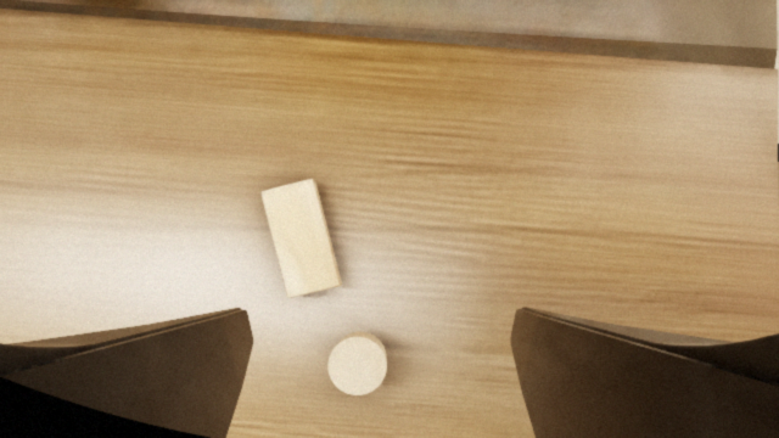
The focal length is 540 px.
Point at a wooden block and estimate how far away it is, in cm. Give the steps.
Pixel: (314, 262)
Endpoints: (287, 185), (314, 291)
Size in pixels = √((314 - 287)² + (291 - 185)²) = 109 px
True size ≈ 6.0 cm
Distance = focal length · true size / size in pixels = 540 · 6.0 / 109 = 29.7 cm
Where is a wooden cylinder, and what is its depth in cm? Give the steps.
Pixel: (362, 358)
Endpoints: (357, 332), (357, 395)
Size in pixels = 395 - 332 = 63 px
True size ≈ 3.1 cm
Distance = focal length · true size / size in pixels = 540 · 3.1 / 63 = 26.6 cm
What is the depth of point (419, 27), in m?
0.322
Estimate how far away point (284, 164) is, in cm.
31.2
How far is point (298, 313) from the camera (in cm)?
30.2
